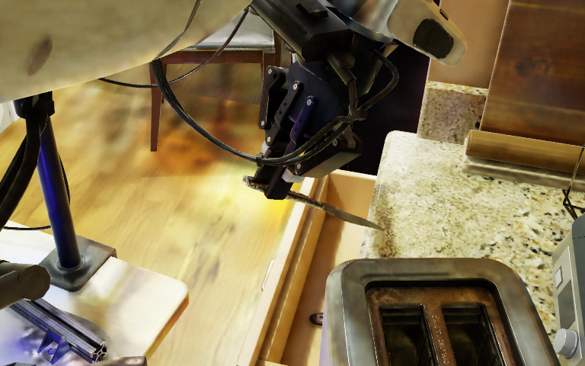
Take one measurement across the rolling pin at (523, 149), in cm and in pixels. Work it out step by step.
Physical span ≈ 4.0 cm
Endpoints: (521, 164), (525, 138)
Apparent span = √((525 − 521)² + (164 − 138)²) = 26 px
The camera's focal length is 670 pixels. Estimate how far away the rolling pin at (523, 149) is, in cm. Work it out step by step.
Depth = focal length × physical span / apparent span = 670 × 4.0 / 26 = 103.1 cm
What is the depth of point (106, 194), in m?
2.389
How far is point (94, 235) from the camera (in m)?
2.223
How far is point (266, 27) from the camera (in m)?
2.423
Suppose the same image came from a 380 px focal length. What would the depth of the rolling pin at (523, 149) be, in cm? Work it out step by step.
Depth = focal length × physical span / apparent span = 380 × 4.0 / 26 = 58.5 cm
